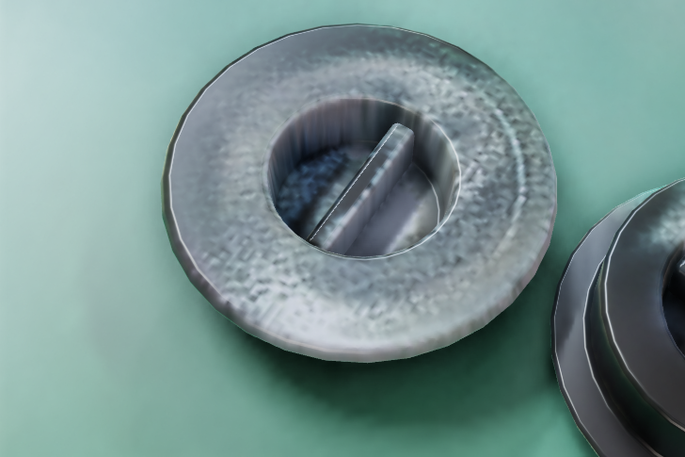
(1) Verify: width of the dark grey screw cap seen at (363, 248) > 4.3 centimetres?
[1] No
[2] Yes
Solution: [2] Yes
